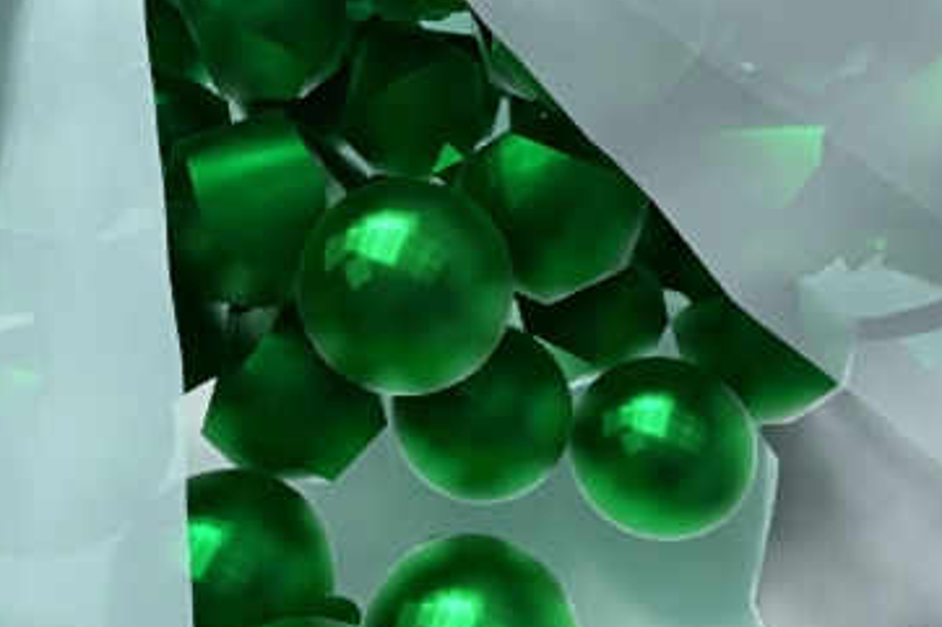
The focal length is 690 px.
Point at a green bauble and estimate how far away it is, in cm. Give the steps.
Position in the image: (417, 303)
Edges: (297, 286), (515, 286)
Size in the image = 515 − 297 = 218 px
Physical size ≈ 3.6 cm
Distance from the camera = focal length × physical size / size in the image = 690 × 3.6 / 218 = 11.4 cm
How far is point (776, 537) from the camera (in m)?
0.161
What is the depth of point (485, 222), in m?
0.115
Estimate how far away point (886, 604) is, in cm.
15.5
